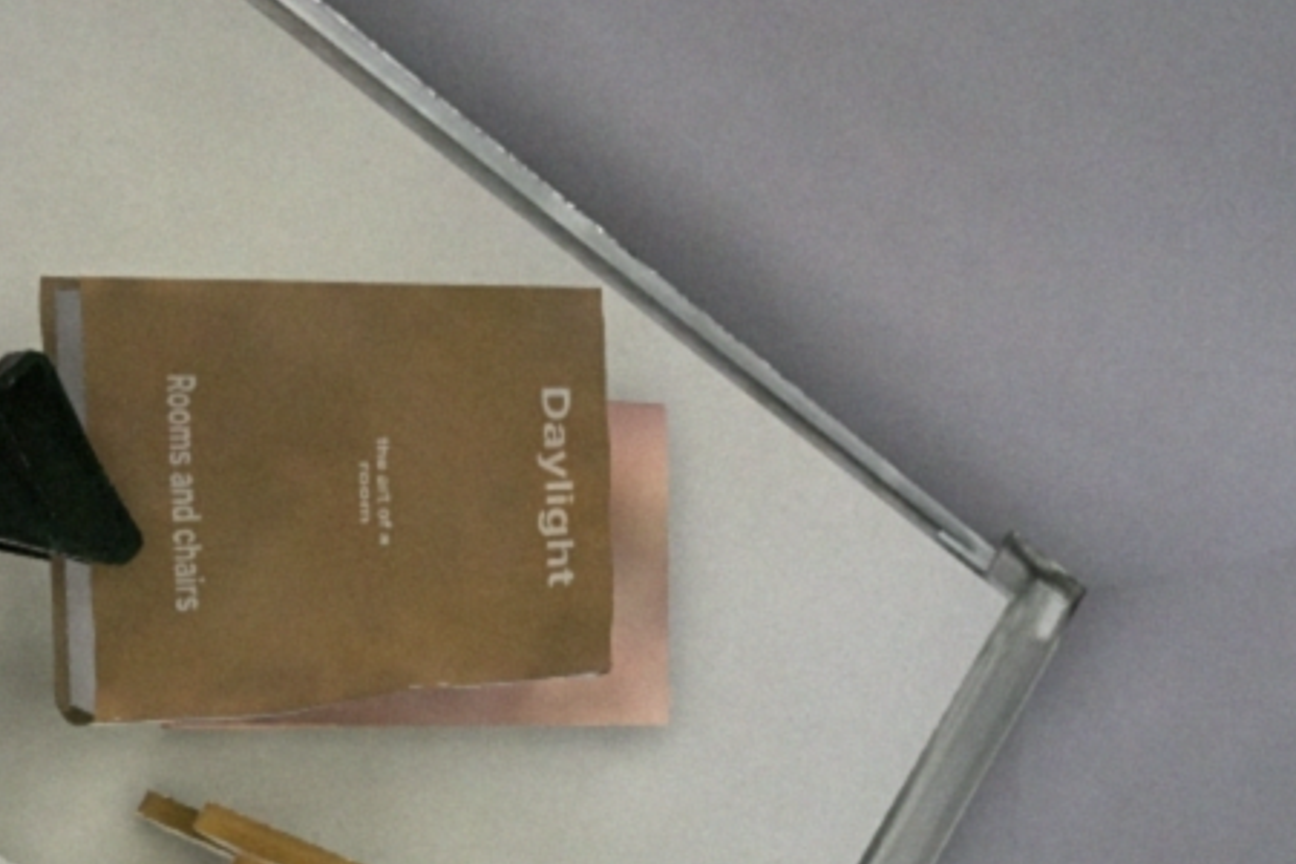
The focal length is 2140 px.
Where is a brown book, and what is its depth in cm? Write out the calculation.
Location: (421, 508)
Edge pixels: (321, 282), (337, 702)
Size in pixels = sqrt((337 - 321)^2 + (702 - 282)^2) = 420 px
True size: about 15.1 cm
Depth = focal length * true size / size in pixels = 2140 * 15.1 / 420 = 76.9 cm
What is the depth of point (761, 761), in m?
1.014
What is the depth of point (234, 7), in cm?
95.7
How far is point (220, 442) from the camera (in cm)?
74.1
